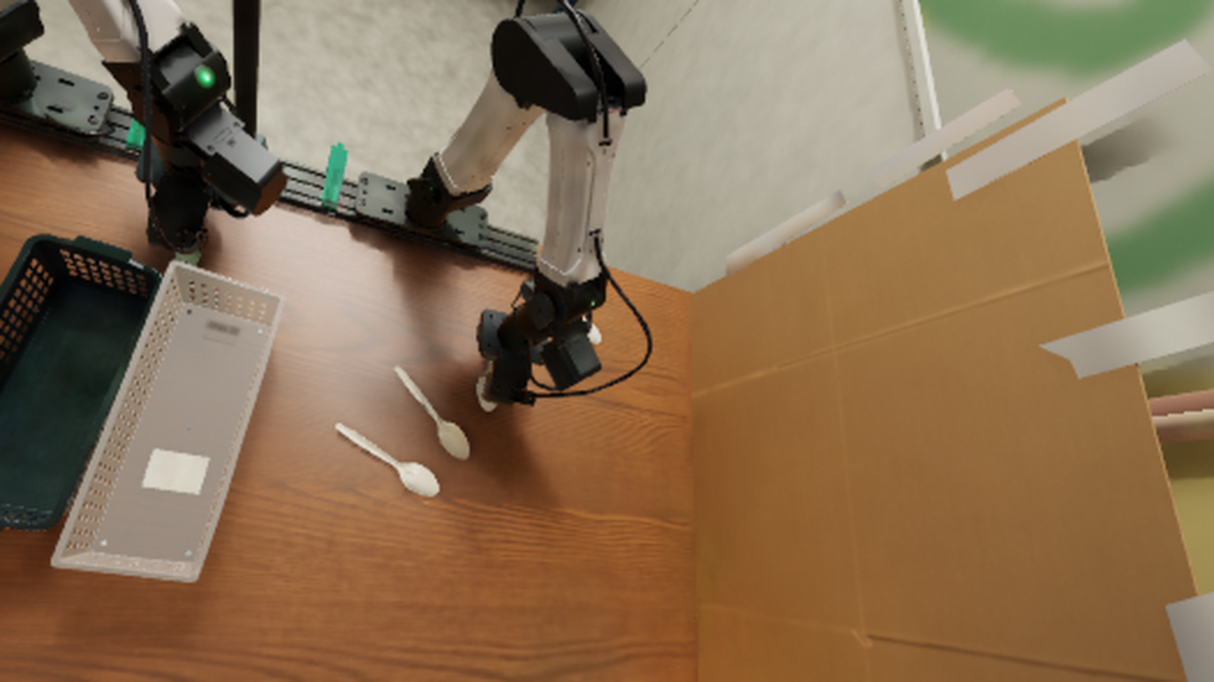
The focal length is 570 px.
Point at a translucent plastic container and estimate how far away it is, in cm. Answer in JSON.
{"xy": [167, 461], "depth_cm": 67.1}
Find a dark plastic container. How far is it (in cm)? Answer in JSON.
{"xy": [19, 428], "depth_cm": 61.7}
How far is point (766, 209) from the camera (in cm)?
103.2
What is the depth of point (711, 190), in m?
1.184
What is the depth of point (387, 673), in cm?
72.9
